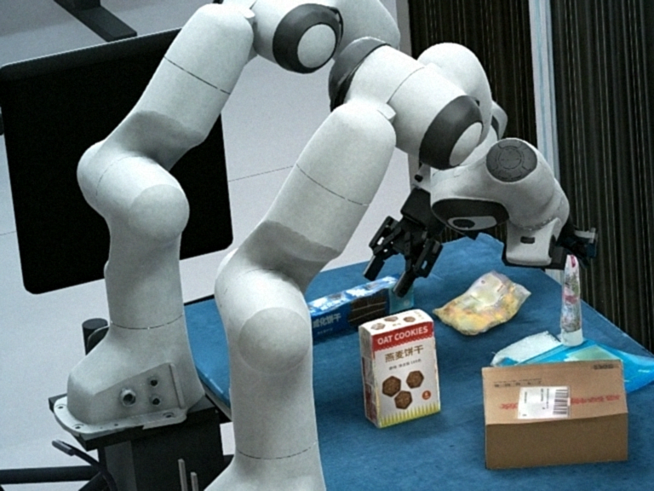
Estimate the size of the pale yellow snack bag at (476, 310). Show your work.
Physical size ≈ 12.4 cm
Edges: (453, 327), (515, 283)
Apparent size = √((515 − 453)² + (327 − 283)²) = 76 px
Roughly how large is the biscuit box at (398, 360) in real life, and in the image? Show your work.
Physical size ≈ 15.9 cm
Edges: (395, 314), (403, 421)
Apparent size = √((403 − 395)² + (421 − 314)²) = 107 px
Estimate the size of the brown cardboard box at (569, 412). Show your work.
Physical size ≈ 20.0 cm
Edges: (484, 418), (627, 408)
Apparent size = √((627 − 484)² + (418 − 408)²) = 143 px
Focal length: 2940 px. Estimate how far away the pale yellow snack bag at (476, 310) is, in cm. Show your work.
Distance from the camera = focal length × physical size / apparent size = 2940 × 12.4 / 76 = 479.7 cm
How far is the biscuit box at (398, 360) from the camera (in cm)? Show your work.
Distance from the camera = focal length × physical size / apparent size = 2940 × 15.9 / 107 = 436.9 cm
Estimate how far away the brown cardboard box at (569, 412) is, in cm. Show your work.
Distance from the camera = focal length × physical size / apparent size = 2940 × 20.0 / 143 = 411.2 cm
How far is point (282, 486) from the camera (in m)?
3.88
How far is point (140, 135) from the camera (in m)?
4.25
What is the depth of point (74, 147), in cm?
515.6
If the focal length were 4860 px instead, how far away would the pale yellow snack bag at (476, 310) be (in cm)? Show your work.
Distance from the camera = focal length × physical size / apparent size = 4860 × 12.4 / 76 = 792.9 cm
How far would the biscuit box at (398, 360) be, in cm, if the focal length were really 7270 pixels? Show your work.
Distance from the camera = focal length × physical size / apparent size = 7270 × 15.9 / 107 = 1080.3 cm
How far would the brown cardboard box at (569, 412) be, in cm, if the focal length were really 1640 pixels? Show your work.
Distance from the camera = focal length × physical size / apparent size = 1640 × 20.0 / 143 = 229.4 cm
